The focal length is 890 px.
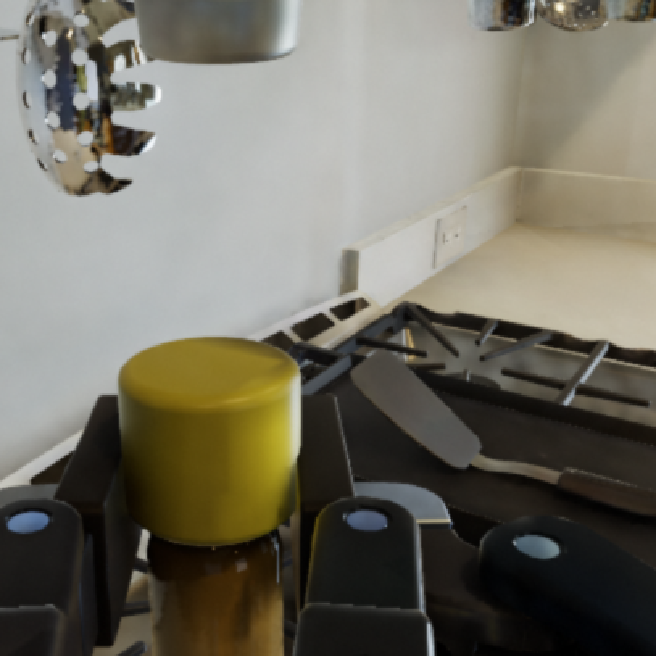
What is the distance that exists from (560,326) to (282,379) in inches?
45.46

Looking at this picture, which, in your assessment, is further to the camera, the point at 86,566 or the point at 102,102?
the point at 102,102

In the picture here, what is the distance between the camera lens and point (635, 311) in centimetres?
129.3

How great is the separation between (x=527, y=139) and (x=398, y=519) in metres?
1.71

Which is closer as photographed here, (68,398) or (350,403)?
(68,398)

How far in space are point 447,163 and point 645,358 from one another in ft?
1.77

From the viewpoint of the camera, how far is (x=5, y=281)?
2.230 feet

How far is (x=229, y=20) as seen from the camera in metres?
0.28

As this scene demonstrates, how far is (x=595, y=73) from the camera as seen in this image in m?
1.63

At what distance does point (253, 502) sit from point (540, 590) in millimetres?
40

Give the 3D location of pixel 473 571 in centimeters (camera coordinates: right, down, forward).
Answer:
(1.6, 2.8, 10.2)

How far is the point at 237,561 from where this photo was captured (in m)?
0.12

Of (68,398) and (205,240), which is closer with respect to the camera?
(68,398)

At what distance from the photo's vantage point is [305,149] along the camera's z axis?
1.05m

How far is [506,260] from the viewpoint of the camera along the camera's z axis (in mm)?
1517

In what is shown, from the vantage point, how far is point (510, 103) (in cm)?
167.1

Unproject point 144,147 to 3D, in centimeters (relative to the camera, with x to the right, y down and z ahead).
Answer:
(-7.7, -7.6, 37.2)

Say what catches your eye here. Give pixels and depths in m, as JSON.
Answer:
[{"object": "silver kitchen utensil", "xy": [52, 10], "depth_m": 0.337}, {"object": "yellow-capped bottle", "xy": [213, 606], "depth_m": 0.122}, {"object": "silver ladle", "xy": [197, 28], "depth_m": 0.276}, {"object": "spatula", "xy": [440, 431], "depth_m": 0.730}, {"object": "metal ladle", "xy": [619, 5], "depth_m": 0.886}]
